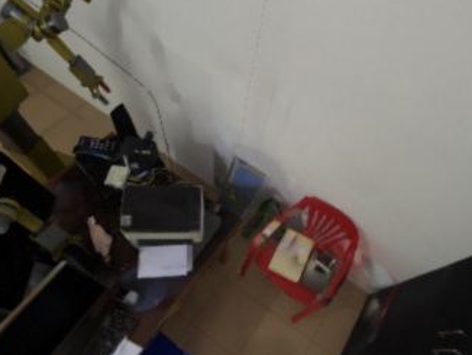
Work out how long the white paper at x=155, y=265 is.
Somewhere around 0.22 metres.

Give your best guess for how wide the white paper at x=155, y=265 is.
0.14 metres

In terms of distance to the camera, which is greater: the white paper at x=155, y=265 or the red plastic chair at x=294, y=260?
Farther: the red plastic chair

If I drew a straight line from the red plastic chair at x=294, y=260 to the white paper at x=155, y=265, how long would it be?
Around 0.87 metres, point to point.

